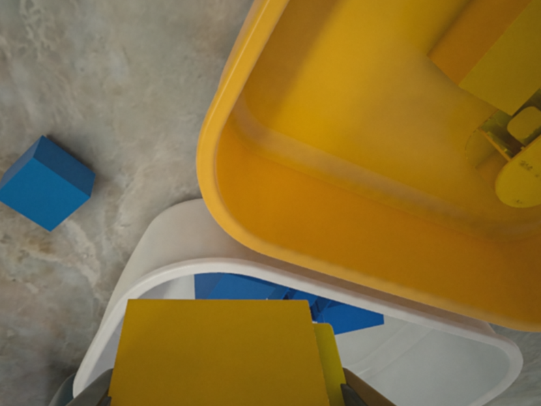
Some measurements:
> Would the gripper have to move left or right to meet the blue toy brick near (47, 183)? Answer in a sentence.
I'd say left.
> Along the tool's pointing axis, how far past the tip is the yellow toy brick near (488, 30)? Answer in a sentence.
I'd say 112 millimeters.
> what's the side-to-side gap from the fingers to the yellow toy brick near (488, 30)
Reply in plain English.
102 millimeters right to line up with the yellow toy brick near (488, 30).
> Along the direction of approach, how far does the blue toy brick near (47, 183) lie ahead of the tips? Tell me briefly.
Something like 128 millimeters.
> Which vertical adjustment, up or down in the camera picture, aims the jaws straight at the yellow toy brick near (488, 30)? Tell me briefly.
In the picture, up.
